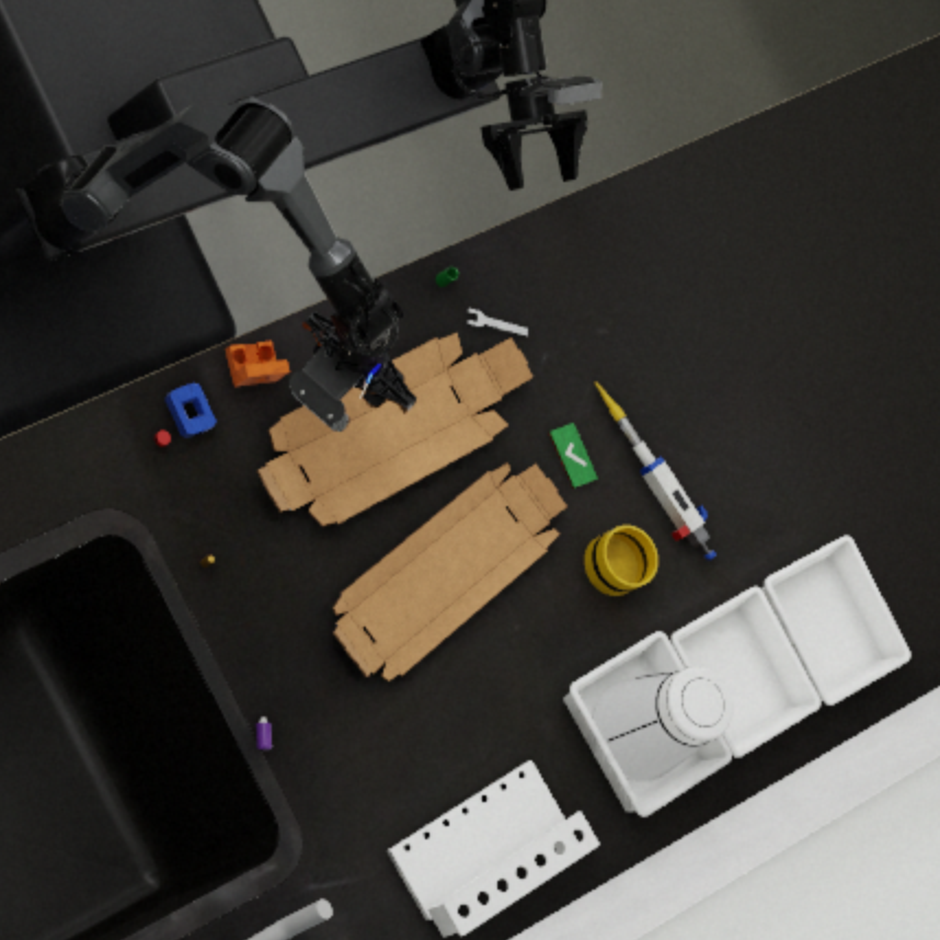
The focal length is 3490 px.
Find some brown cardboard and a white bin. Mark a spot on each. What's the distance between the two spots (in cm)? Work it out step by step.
Brown cardboard: pixel (445, 559), depth ≈ 441.3 cm
White bin: pixel (719, 645), depth ≈ 459.9 cm
Offset across the image ≈ 36.9 cm
Depth offset = 459.9 − 441.3 = 18.6 cm
Total distance = √(offset across the image² + depth offset²) = √(36.9² + 18.6²) = 41.3 cm
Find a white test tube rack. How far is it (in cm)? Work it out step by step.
Position in the image: (476, 827)
Opposite edges: (463, 802), (522, 895)
Size in the image = √((522 − 463)² + (895 − 802)²) = 110 px
Actual size ≈ 14.2 cm
Distance = focal length × actual size ÷ size in the image = 3490 × 14.2 ÷ 110 = 450.5 cm
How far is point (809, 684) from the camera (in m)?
4.60
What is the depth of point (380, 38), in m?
5.65
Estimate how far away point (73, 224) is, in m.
4.13
